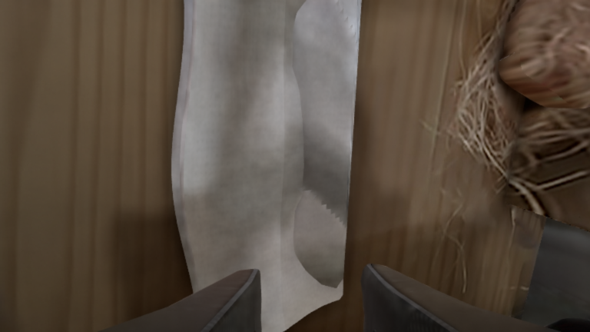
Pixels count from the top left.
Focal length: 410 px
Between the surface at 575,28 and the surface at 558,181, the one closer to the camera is the surface at 575,28.
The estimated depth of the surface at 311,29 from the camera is 0.132 metres.
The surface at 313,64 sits 0.135 metres from the camera.
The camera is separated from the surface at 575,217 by 0.198 metres.
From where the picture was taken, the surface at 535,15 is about 0.173 metres away.
